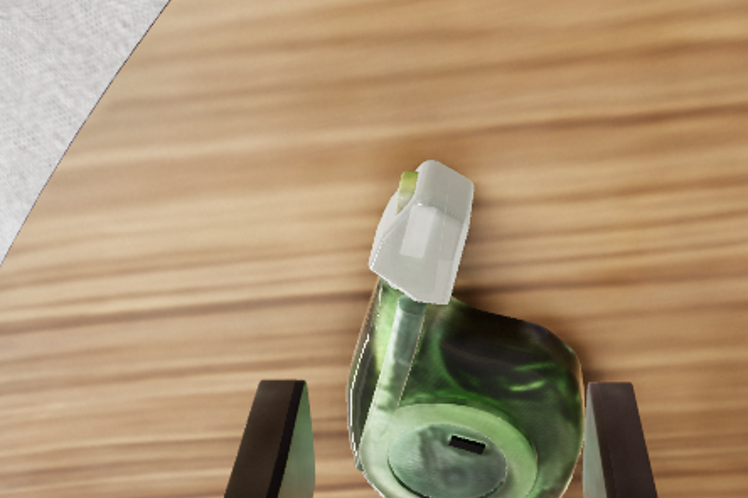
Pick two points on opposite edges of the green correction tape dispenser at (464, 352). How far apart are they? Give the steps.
Physical size ≈ 3.9 cm
Edges: (359, 333), (580, 373)
Size in the image = √((580 - 359)² + (373 - 333)²) = 225 px
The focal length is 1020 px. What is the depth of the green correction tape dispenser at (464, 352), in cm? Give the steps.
Distance = focal length × physical size / size in the image = 1020 × 3.9 / 225 = 17.7 cm
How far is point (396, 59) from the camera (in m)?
0.150
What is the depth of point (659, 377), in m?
0.185
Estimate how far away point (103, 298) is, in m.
0.183
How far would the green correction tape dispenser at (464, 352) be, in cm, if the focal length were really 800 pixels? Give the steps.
Distance = focal length × physical size / size in the image = 800 × 3.9 / 225 = 13.9 cm
